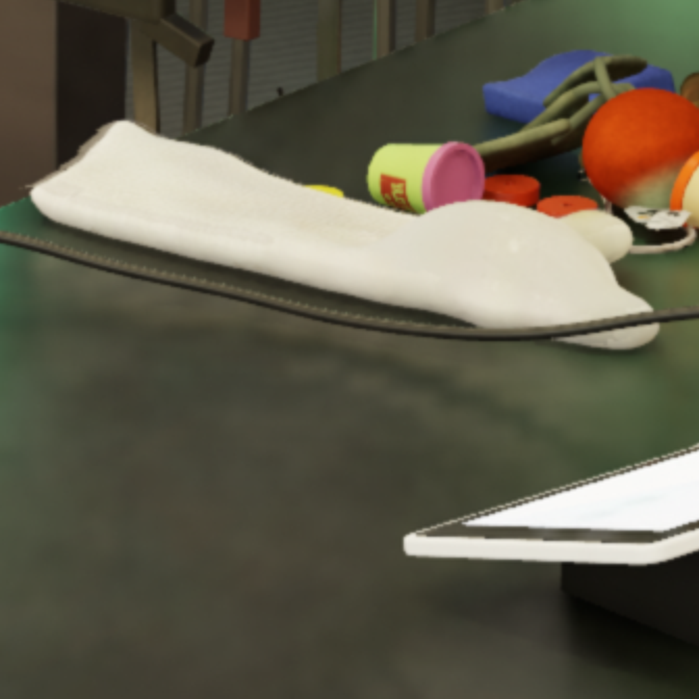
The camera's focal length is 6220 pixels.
Which is the far one, the spot at pixel (641,664) or the white cloth near (146,179)? Answer: I'd go with the white cloth near (146,179).
Tell me if the spot at pixel (442,456) is nearer to the camera than 1 meter. (Y/N) Answer: N
Compute the depth difference, the spot at pixel (687,28) minus the spot at pixel (670,325). Answer: It's 0.55 meters deeper.
